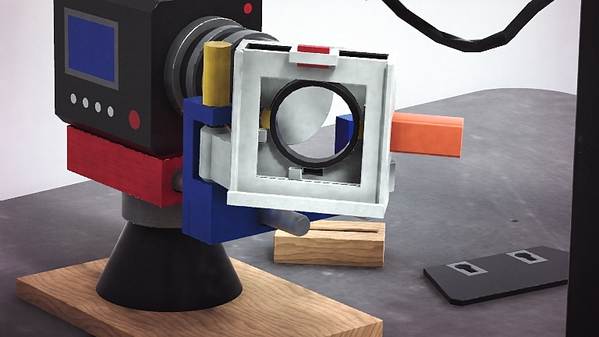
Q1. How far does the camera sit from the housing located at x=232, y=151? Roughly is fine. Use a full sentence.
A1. The camera sees the housing located at x=232, y=151 at a depth of 37 inches.

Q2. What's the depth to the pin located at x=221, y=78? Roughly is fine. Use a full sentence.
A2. The distance between the lens and the pin located at x=221, y=78 is 38 inches.

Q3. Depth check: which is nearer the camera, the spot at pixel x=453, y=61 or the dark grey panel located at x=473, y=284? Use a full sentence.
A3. Depth-wise, of the spot at pixel x=453, y=61 and the dark grey panel located at x=473, y=284, the nearer is the dark grey panel located at x=473, y=284.

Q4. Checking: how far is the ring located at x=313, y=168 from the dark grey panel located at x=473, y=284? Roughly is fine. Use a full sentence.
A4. A straight line from the ring located at x=313, y=168 to the dark grey panel located at x=473, y=284 would be 10 inches long.

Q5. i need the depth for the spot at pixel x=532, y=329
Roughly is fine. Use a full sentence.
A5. In this image, the depth of the spot at pixel x=532, y=329 is roughly 44 inches.

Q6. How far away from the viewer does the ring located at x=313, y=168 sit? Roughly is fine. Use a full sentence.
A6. In this image, the depth of the ring located at x=313, y=168 is roughly 38 inches.

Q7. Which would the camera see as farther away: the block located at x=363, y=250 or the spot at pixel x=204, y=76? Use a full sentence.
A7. Between the block located at x=363, y=250 and the spot at pixel x=204, y=76, the object deeper in the scene is the block located at x=363, y=250.

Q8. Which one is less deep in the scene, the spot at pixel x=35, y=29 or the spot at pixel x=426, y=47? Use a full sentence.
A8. Checking the spot at pixel x=35, y=29 against the spot at pixel x=426, y=47, the one with less depth is the spot at pixel x=35, y=29.

